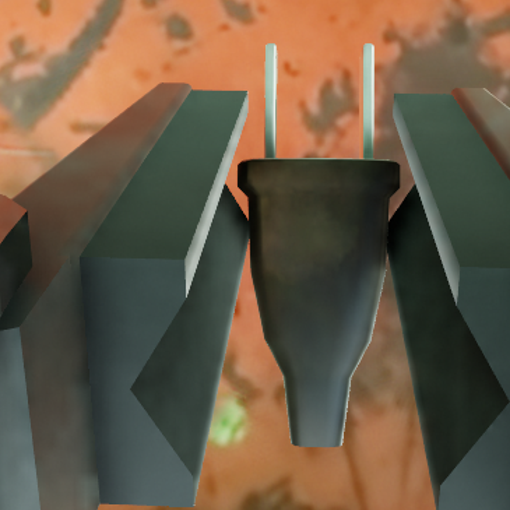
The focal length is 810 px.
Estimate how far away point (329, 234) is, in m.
0.105
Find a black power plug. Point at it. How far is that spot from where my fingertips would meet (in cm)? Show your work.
Where the fingertips would meet: at (318, 173), depth ≈ 10.9 cm
Black power plug: at (301, 256), depth ≈ 10.5 cm
Forward = object depth - fingertip depth = 10.5 - 10.9 = -0.4 cm
Right of the fingertips ≈ -0.2 cm
Down from the fingertips ≈ 1.1 cm
Distance = √(forward² + right² + down²) = √((-0.4)² + (-0.2)² + 1.1²) = 1.2 cm
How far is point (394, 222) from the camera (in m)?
0.109
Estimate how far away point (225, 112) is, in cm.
9.6
